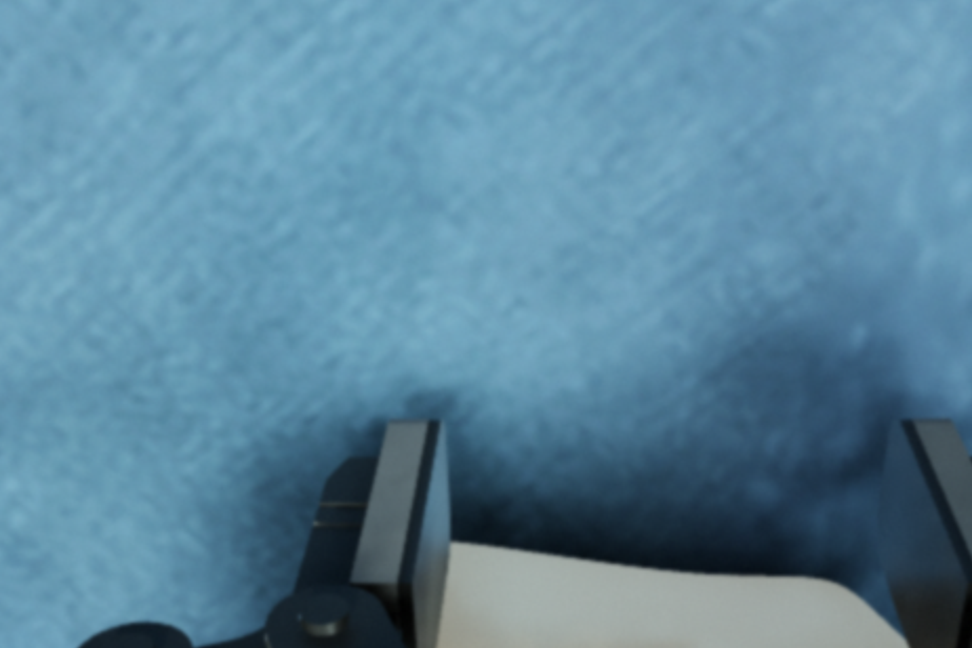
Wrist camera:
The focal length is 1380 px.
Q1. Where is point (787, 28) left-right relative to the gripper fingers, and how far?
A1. 0.013 meters to the right

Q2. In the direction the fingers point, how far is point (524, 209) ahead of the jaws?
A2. Around 0.011 meters

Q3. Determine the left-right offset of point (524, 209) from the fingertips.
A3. 0.018 meters to the left

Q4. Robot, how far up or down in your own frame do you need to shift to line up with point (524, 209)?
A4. 0.034 meters up

